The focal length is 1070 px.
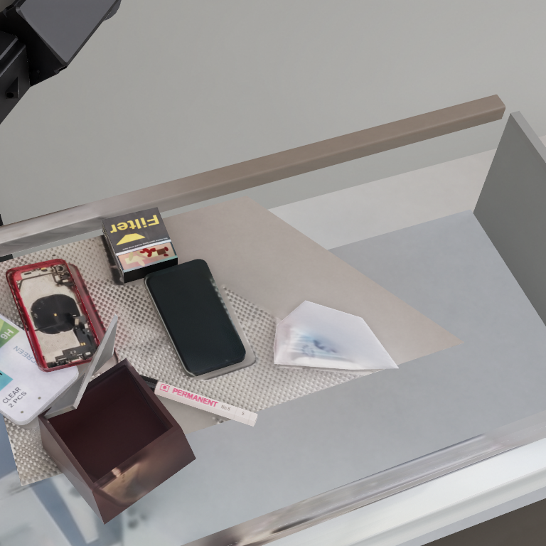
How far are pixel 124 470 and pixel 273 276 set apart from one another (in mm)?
347

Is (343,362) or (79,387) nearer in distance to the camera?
(79,387)

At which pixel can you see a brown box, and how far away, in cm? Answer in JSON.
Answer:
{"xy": [120, 424], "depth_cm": 118.1}

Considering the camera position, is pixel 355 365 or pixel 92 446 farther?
pixel 355 365

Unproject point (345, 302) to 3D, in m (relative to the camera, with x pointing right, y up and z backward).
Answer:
(0.090, -0.036, -1.313)

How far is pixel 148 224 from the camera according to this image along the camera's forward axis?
1327 millimetres

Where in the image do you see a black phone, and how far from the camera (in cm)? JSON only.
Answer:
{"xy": [178, 303], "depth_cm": 127.9}

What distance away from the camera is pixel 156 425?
1184mm

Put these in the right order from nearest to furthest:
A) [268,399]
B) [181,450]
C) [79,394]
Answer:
1. [79,394]
2. [181,450]
3. [268,399]

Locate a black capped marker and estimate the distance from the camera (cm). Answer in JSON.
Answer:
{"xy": [205, 404], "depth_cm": 119.7}

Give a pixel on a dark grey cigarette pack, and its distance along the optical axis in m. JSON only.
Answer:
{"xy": [138, 237], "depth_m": 1.314}

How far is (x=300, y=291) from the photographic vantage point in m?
1.317

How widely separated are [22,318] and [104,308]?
0.099 meters

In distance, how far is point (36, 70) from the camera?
115.3 centimetres

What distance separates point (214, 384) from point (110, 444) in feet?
0.459

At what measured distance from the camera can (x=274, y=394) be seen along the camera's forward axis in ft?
4.033

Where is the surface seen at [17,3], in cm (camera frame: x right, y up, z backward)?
(-26.5, 28.0, -110.8)

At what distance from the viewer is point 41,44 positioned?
1123 mm

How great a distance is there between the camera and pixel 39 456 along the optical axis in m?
1.160

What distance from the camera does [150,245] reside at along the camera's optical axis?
4.291 ft

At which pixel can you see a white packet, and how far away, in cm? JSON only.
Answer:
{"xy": [342, 343], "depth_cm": 126.6}

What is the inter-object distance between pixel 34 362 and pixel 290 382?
294 millimetres
